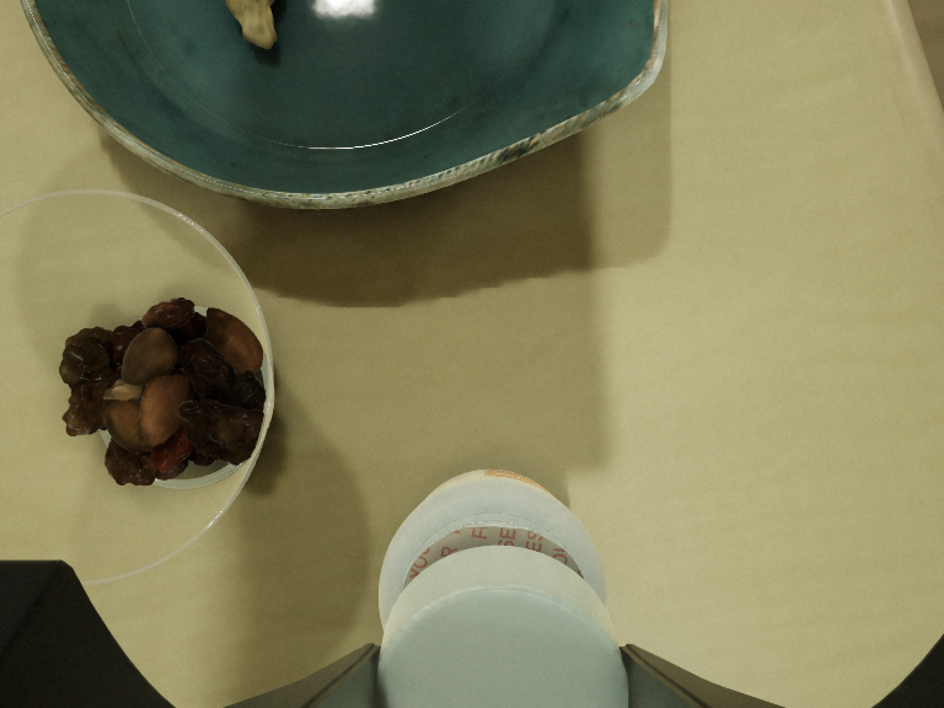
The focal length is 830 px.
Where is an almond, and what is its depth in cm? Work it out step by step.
Location: (166, 405)
Edge pixels: (146, 443), (179, 370)
Apparent size = sqrt((179 - 146)**2 + (443 - 370)**2) = 80 px
Physical size ~ 2.2 cm
Distance from the camera = focal length * physical size / apparent size = 830 * 2.2 / 80 = 22.8 cm
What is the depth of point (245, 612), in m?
0.244
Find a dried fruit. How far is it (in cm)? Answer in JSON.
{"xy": [215, 436], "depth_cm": 23.1}
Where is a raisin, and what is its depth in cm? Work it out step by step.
Location: (212, 371)
Edge pixels: (193, 340), (220, 390)
Apparent size = sqrt((220 - 193)**2 + (390 - 340)**2) = 57 px
Physical size ~ 1.6 cm
Distance from the camera = focal length * physical size / apparent size = 830 * 1.6 / 57 = 23.3 cm
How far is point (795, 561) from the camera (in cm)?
23.7
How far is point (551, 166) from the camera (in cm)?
25.2
